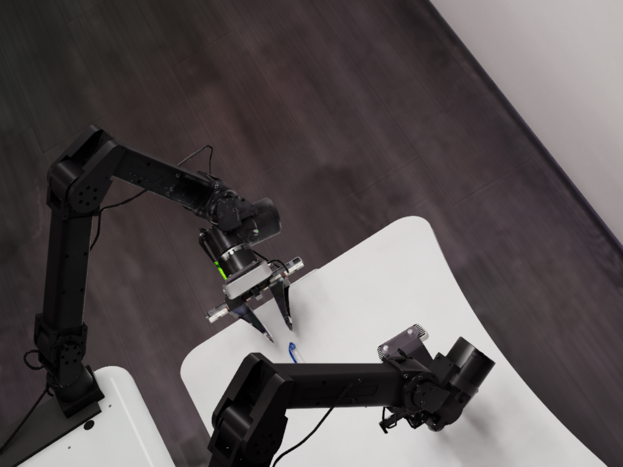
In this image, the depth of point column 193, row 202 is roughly 3.03 meters.
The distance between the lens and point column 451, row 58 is 4.50 meters.
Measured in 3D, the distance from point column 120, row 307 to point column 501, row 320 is 0.95 meters.
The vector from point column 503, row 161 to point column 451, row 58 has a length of 0.41 meters.
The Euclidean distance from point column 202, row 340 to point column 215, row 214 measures 1.18 meters.
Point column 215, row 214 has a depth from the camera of 3.06 meters.
